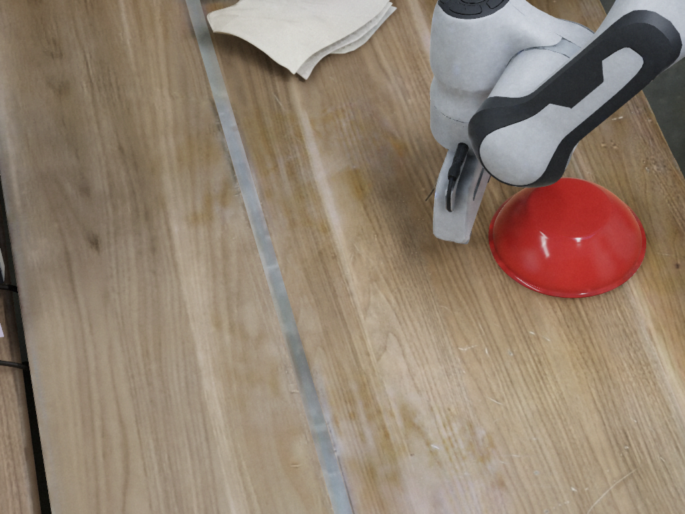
(1) From the camera, how far is the red dish at (x=553, y=235)? Answer in a sentence.
Solution: The range from the camera to the red dish at (x=553, y=235) is 202 cm.
(2) How much distance separates the camera from the spot at pixel (x=420, y=125)? Answer in a sentence.
Solution: Seen from the camera, the spot at pixel (x=420, y=125) lies at a depth of 221 cm.
(3) Tell me the distance from the viewpoint to the spot at pixel (x=59, y=450). Answer in a sentence.
Solution: Along the camera's viewing axis, the spot at pixel (x=59, y=450) is 191 cm out.
(4) How far back from the lens is the spot at pixel (x=100, y=251)? Answer in a sentence.
Solution: The spot at pixel (x=100, y=251) sits 209 cm from the camera.
(5) what depth is the spot at pixel (x=85, y=128) at
Answer in a sentence.
Solution: The distance between the lens and the spot at pixel (x=85, y=128) is 221 cm.
(6) If I'm looking through this camera, how far away is the spot at pixel (x=110, y=132)? Answer in a sentence.
Solution: The scene depth at the spot at pixel (x=110, y=132) is 221 cm.
